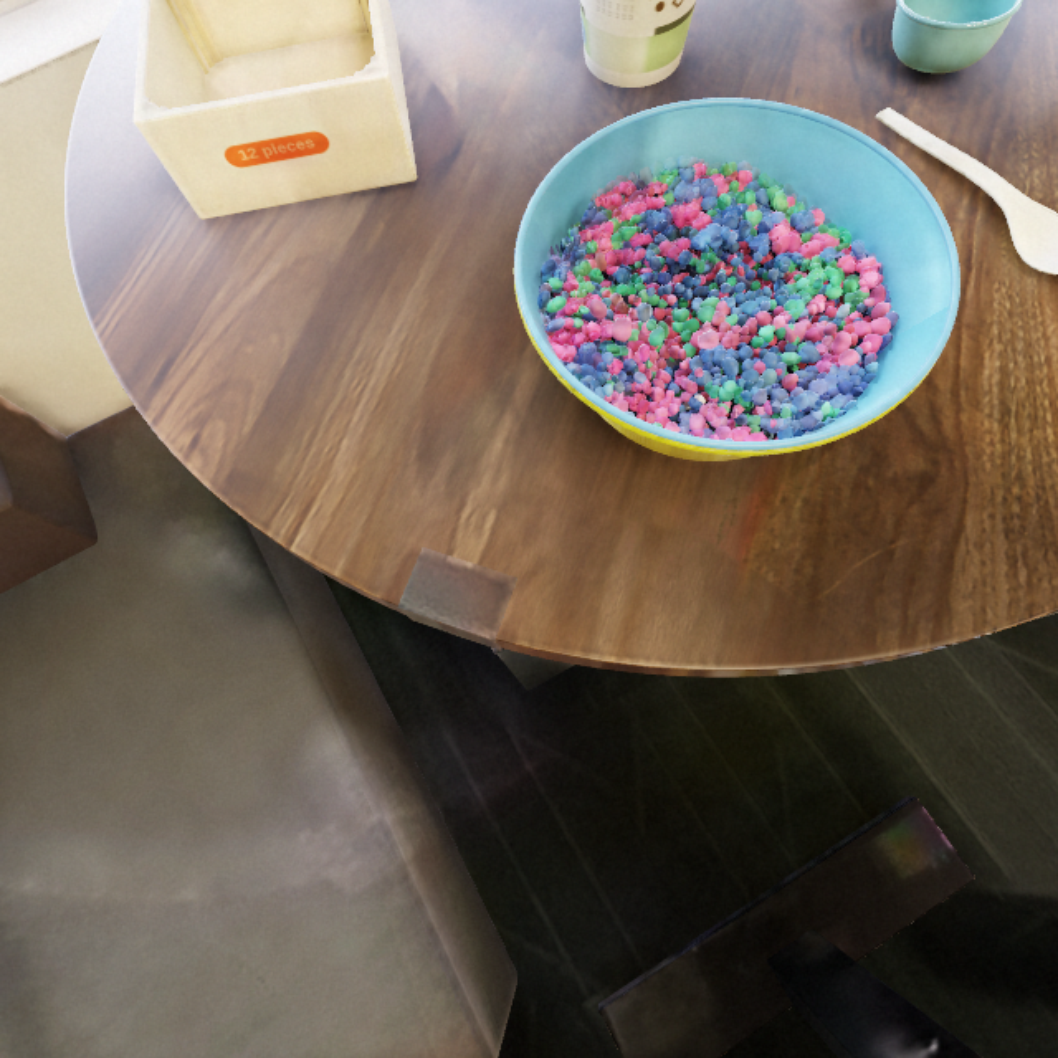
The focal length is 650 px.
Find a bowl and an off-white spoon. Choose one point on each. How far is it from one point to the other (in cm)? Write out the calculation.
Bowl: pixel (870, 210), depth ~ 28.5 cm
Off-white spoon: pixel (1032, 225), depth ~ 33.3 cm
Gap in the image plane ~ 11.0 cm
Depth gap = 33.3 - 28.5 = 4.8 cm
Straight-line distance = sqrt(gap in the image plane**2 + depth gap**2) = sqrt(11.0**2 + 4.8**2) = 12.0 cm
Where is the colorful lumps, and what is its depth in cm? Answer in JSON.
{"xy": [614, 214], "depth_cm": 30.3}
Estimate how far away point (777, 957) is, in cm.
99.9
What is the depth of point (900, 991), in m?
1.09
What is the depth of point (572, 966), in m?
1.14
